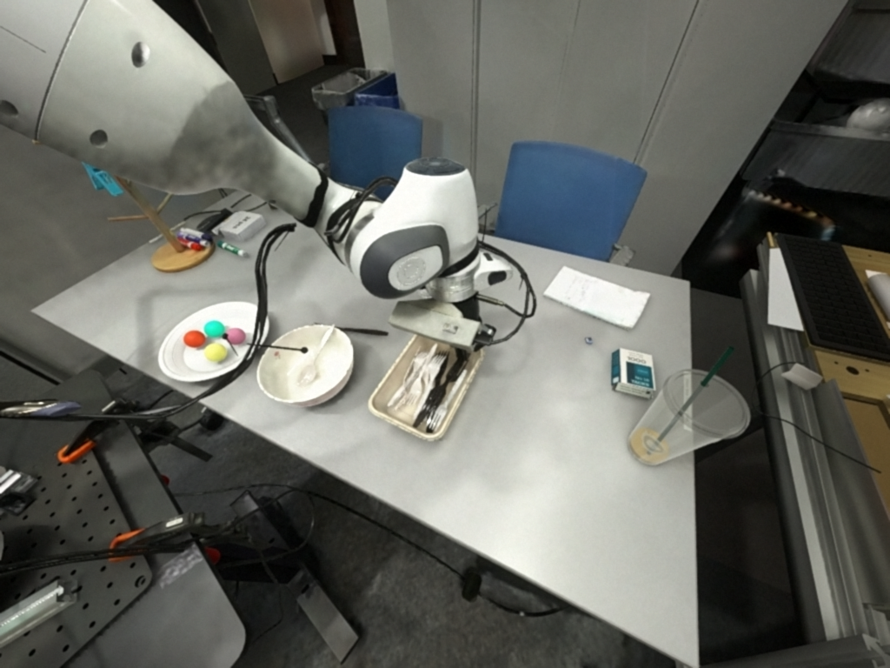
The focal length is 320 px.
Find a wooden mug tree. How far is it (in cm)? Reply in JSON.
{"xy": [162, 260], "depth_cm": 92.0}
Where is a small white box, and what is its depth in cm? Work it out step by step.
Position in the image: (244, 221)
Edge pixels: (226, 237), (257, 214)
Span in pixels = √((257 - 226)² + (237 - 214)²) = 39 px
Real span ≈ 12.1 cm
Depth = focal length · real span / span in pixels = 320 · 12.1 / 39 = 99.3 cm
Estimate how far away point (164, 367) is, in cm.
66.2
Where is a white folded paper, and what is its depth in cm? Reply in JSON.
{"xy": [614, 308], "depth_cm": 76.0}
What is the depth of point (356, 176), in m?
1.503
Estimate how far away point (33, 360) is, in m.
1.219
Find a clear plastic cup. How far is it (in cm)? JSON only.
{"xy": [668, 444], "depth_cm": 46.1}
